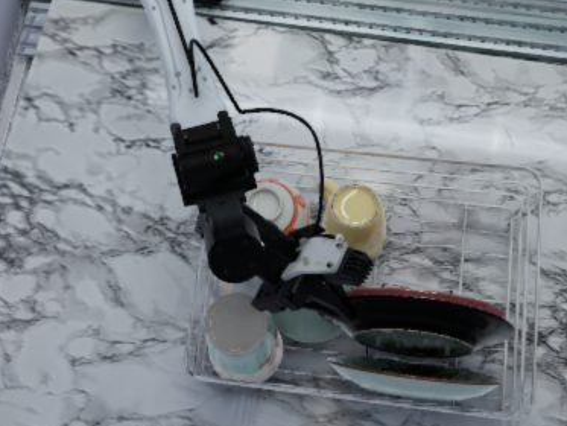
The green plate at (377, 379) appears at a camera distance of 1.2m.
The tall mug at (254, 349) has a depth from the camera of 1.2m.
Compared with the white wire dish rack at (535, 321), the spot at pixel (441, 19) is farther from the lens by 0.3m.
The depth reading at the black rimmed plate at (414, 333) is 1.2m.
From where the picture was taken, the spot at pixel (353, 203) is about 1.3m away.
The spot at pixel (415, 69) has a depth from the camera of 1.5m.
